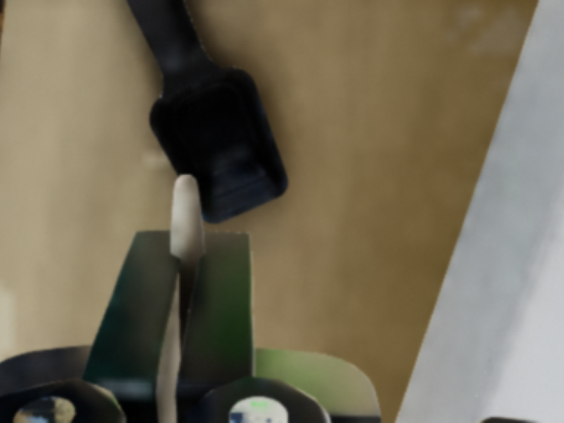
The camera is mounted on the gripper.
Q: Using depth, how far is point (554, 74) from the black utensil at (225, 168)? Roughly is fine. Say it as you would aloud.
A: Six inches
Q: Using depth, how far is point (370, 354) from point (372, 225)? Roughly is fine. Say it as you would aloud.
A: Three inches
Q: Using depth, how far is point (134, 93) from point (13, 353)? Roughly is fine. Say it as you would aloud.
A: Five inches
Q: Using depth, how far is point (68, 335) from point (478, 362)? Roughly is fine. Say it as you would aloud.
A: Nine inches
